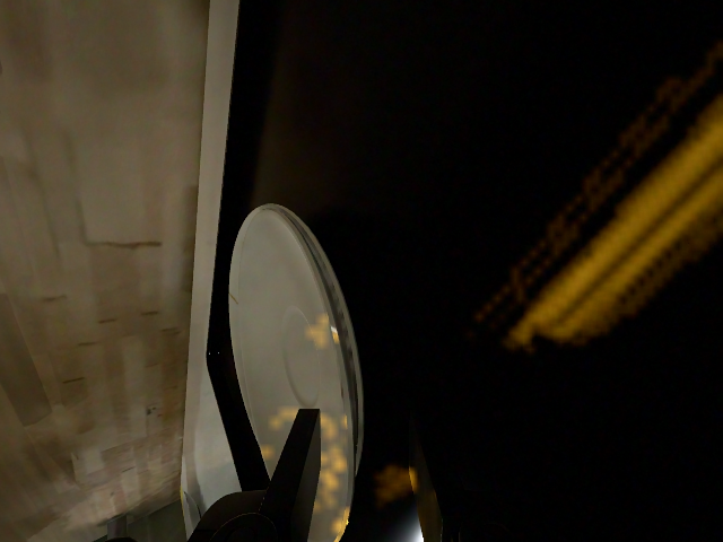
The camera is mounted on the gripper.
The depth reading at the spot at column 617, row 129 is 60 mm.
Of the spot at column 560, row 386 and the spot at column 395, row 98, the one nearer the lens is the spot at column 560, row 386.
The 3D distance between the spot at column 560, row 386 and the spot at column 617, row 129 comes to 58 mm.
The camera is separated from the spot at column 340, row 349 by 84 mm.
